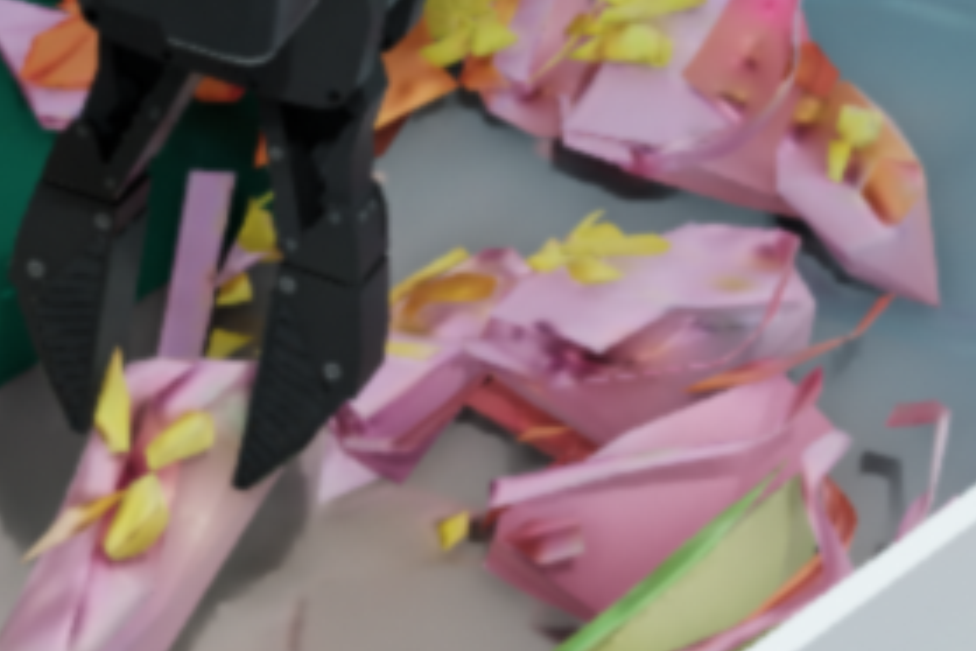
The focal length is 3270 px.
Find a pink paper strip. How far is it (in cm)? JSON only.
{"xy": [183, 327], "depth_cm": 115.6}
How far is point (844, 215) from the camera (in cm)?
118.6
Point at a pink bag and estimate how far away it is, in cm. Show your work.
Position in the image: (99, 593)
Edges: (63, 504), (216, 571)
Span in pixels = sqrt((216 - 63)^2 + (571 - 504)^2) = 167 px
True span: about 4.7 cm
Depth = focal length * true span / span in pixels = 3270 * 4.7 / 167 = 92.0 cm
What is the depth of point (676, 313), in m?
1.121
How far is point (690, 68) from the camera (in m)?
1.206
